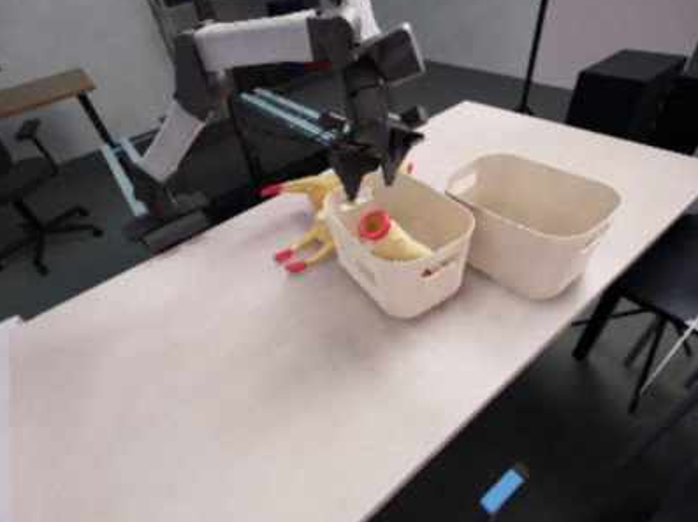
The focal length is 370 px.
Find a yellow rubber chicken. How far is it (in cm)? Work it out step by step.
Position in the image: (405, 246)
Edge pixels: (364, 218), (411, 260)
Size in pixels = √((411 − 364)² + (260 − 218)²) = 63 px
Actual size ≈ 9.2 cm
Depth = focal length × actual size / size in pixels = 370 × 9.2 / 63 = 54.0 cm
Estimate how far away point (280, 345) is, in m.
0.62
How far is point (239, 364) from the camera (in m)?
0.61
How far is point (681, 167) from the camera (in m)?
0.82
